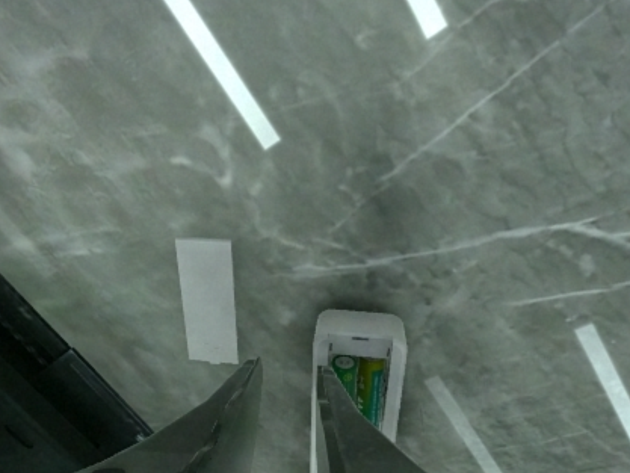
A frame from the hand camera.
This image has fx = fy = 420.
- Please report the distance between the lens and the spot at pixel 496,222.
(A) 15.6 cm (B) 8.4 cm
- A
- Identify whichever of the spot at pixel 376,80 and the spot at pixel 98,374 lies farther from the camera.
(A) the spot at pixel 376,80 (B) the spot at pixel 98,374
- B
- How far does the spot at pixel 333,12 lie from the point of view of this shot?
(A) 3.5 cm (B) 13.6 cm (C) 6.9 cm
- B
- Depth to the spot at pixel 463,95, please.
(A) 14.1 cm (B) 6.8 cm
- A
